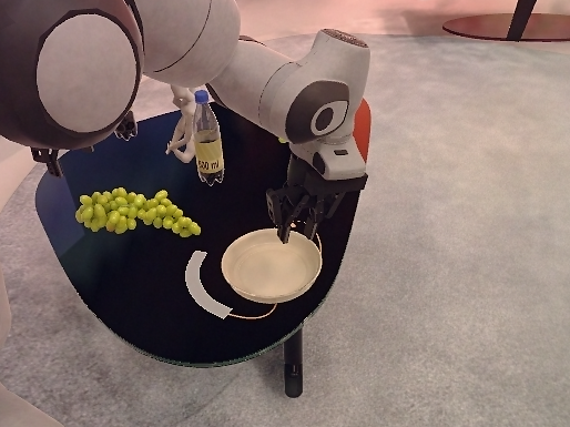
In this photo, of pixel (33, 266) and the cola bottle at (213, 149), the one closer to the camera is the cola bottle at (213, 149).
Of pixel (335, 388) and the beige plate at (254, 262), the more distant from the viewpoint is pixel (335, 388).
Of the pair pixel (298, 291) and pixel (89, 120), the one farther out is pixel (298, 291).
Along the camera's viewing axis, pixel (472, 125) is 7.5 ft out.
